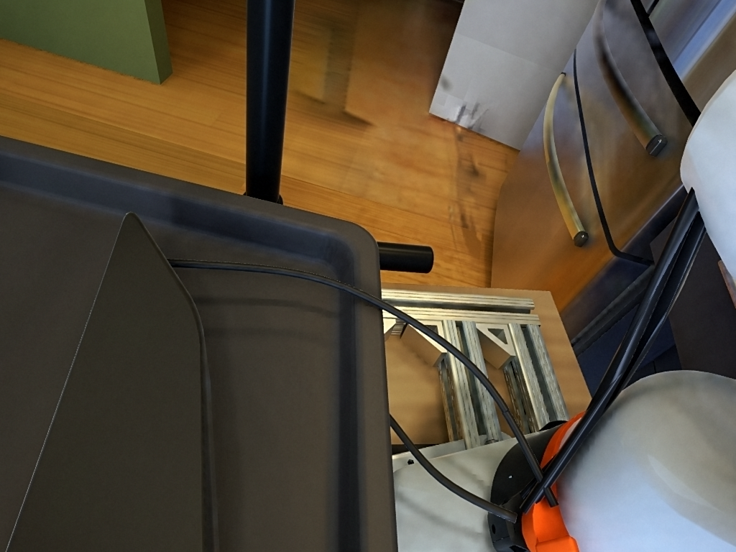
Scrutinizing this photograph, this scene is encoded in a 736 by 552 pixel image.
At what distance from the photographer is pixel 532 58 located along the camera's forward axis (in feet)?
6.011

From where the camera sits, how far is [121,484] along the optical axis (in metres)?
0.155

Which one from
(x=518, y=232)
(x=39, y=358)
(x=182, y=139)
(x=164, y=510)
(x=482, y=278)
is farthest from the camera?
(x=182, y=139)

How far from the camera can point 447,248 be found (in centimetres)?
165.8

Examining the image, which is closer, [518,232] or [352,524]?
[352,524]

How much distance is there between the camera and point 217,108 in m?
1.930

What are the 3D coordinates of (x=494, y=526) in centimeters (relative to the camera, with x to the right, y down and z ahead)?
(7.5, 14.8, 26.6)

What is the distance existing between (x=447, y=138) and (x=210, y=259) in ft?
6.455

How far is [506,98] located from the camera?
198.1 centimetres

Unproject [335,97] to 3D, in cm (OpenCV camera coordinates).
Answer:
(-15.6, -85.2, 214.7)

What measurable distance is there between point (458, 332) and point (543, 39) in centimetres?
172.5

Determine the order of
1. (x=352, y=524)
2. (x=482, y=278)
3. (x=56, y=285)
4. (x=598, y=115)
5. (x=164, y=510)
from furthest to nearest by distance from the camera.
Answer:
(x=482, y=278), (x=598, y=115), (x=56, y=285), (x=352, y=524), (x=164, y=510)

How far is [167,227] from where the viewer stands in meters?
0.309

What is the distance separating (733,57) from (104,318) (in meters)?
0.841

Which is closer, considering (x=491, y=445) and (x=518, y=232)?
(x=491, y=445)

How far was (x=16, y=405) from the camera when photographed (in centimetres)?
22.4

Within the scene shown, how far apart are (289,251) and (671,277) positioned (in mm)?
221

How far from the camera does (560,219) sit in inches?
41.94

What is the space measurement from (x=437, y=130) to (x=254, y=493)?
210.2 cm

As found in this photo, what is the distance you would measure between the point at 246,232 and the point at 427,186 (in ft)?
5.320

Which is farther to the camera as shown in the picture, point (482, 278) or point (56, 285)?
point (482, 278)

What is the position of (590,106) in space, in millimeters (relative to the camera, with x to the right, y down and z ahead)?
(536, -408, 1085)

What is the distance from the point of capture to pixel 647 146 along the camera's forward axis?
0.768 meters
